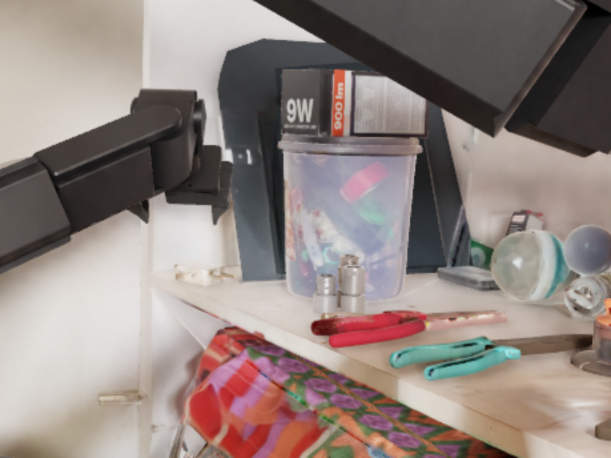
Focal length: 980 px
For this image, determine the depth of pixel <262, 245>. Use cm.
126.0
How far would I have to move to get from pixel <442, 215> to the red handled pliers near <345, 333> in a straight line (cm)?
51.4
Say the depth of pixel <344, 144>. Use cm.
108.9
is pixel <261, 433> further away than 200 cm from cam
nope
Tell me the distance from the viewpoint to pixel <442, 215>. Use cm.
138.3
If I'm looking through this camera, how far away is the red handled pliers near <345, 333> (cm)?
90.7
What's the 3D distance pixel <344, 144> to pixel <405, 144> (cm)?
7.6
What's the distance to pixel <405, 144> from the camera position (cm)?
111.4
